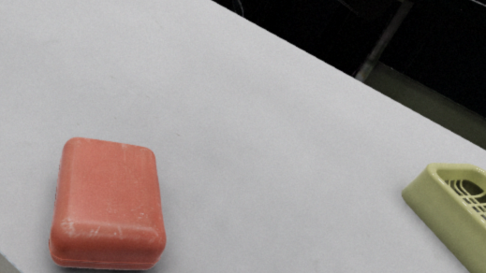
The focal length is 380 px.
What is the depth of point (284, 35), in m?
2.013
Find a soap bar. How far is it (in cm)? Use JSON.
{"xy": [100, 193], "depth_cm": 19.0}
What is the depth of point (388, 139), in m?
0.416
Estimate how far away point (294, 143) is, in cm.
34.8
